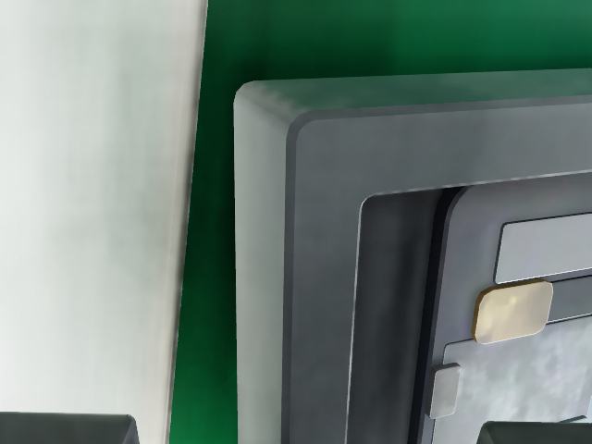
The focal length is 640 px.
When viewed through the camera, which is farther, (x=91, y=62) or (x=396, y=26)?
(x=396, y=26)

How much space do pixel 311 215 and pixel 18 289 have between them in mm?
78

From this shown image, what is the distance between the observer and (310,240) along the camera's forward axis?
102mm

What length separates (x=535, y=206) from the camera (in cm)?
13.3

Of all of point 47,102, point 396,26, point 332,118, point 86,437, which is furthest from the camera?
point 396,26

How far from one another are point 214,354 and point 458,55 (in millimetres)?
105

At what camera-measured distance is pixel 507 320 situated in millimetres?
140

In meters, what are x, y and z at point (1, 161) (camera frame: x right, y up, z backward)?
(-0.060, 0.012, -0.131)

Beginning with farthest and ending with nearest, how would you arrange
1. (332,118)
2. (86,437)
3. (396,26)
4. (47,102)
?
(396,26) → (47,102) → (332,118) → (86,437)

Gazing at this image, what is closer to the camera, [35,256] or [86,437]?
[86,437]

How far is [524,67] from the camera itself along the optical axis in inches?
7.14

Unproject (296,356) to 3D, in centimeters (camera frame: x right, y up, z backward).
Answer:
(0.0, -2.3, -10.9)

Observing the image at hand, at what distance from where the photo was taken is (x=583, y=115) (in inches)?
4.45

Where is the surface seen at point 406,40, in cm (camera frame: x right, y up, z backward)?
(2.8, 4.7, -16.4)

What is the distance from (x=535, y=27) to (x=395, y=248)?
3.49 inches

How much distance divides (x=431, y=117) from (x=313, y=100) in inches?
0.75

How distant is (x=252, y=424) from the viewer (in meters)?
0.134

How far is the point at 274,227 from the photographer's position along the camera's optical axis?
0.105 metres

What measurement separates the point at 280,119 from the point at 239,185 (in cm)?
2.8

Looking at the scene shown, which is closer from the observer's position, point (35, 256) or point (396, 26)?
point (35, 256)

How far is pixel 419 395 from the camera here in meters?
0.143

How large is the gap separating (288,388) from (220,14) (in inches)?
3.33

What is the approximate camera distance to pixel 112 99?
0.134 metres
